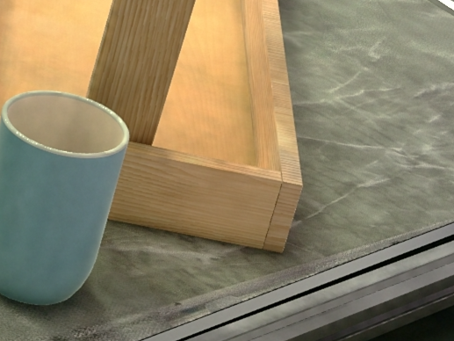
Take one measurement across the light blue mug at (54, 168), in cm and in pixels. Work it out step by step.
Physical span ≈ 12.6 cm
Endpoints: (21, 302), (73, 94)
Span in the image = √((73 - 21)² + (302 - 94)²) = 214 px
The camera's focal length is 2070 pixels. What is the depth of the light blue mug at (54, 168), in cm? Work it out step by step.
Depth = focal length × physical span / span in the image = 2070 × 12.6 / 214 = 121.9 cm
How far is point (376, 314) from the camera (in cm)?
133.5
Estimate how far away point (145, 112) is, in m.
1.299
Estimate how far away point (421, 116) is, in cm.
156.4
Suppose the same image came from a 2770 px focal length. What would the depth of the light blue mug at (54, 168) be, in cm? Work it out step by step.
Depth = focal length × physical span / span in the image = 2770 × 12.6 / 214 = 163.1 cm
